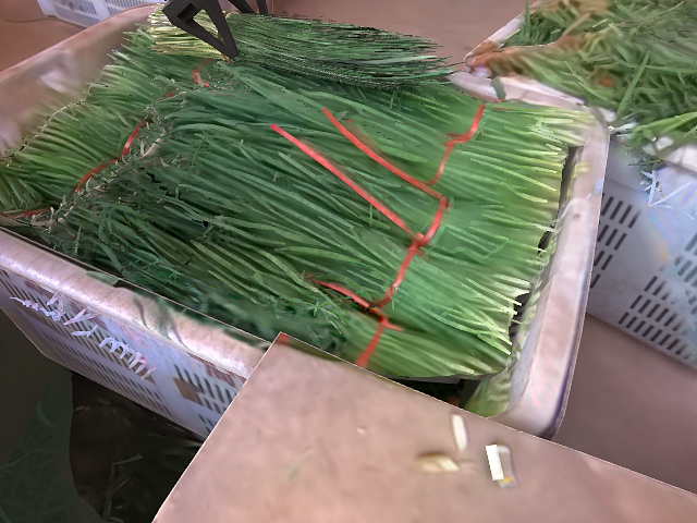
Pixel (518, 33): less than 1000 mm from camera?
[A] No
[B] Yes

B

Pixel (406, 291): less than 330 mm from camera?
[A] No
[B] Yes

A

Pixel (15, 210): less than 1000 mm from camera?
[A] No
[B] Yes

B

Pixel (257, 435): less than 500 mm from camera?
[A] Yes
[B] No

A

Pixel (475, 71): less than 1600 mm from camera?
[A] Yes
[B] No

A

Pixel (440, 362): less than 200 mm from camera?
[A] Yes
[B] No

B

